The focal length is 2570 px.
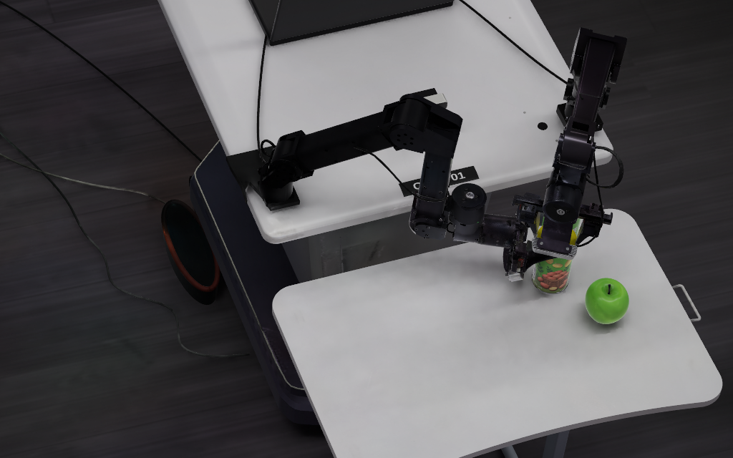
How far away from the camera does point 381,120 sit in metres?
4.45

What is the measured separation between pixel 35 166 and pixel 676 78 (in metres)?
1.50

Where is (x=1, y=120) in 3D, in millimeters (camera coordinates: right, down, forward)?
(-817, -242, 5748)

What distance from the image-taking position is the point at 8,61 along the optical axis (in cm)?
586.4

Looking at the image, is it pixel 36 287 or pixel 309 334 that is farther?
pixel 36 287

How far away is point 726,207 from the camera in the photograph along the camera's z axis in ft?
18.84

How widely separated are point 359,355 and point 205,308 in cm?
93.9

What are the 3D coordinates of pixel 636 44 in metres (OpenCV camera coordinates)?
(0.634, -0.435, 6.045)

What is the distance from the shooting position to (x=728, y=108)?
233.65 inches

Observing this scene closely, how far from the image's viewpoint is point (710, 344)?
5.49m

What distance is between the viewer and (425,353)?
4.59 m

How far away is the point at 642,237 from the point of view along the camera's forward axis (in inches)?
188.97

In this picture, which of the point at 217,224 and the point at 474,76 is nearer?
the point at 474,76

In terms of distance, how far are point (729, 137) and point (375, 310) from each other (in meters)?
1.52

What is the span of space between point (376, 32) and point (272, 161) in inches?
20.12

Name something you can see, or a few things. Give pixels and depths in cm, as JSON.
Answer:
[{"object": "green apple", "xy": [612, 298], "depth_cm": 461.3}]

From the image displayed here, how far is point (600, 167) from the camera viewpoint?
18.993ft

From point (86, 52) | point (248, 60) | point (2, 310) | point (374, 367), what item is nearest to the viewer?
point (374, 367)
